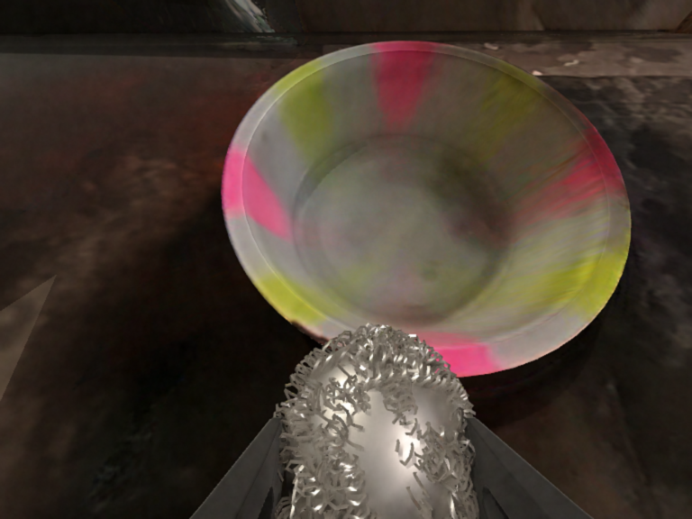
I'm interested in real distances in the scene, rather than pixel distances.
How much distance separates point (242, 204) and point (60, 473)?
26.5cm

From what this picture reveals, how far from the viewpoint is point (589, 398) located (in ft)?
0.871

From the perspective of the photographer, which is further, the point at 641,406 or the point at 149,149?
the point at 149,149

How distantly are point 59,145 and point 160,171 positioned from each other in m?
0.145

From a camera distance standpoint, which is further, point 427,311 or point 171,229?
point 171,229

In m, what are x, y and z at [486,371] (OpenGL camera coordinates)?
(0.084, -0.067, -0.181)

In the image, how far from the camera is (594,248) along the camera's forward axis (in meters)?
0.222

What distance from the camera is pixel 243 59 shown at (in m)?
0.449

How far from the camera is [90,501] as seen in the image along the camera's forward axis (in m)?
0.237

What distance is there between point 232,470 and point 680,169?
1.794 feet

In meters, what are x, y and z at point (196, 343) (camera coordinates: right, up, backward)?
(-0.141, -0.080, -0.285)

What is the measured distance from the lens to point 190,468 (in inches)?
9.66

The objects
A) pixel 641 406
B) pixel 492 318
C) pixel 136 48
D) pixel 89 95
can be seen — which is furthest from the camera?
pixel 136 48

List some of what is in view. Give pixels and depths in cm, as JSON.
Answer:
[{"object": "pink yellow white basin", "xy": [396, 139], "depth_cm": 36.3}]

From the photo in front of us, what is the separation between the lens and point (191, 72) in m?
0.438

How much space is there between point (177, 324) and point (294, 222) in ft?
0.495

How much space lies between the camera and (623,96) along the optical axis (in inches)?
16.38

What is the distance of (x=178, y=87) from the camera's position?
0.426 metres
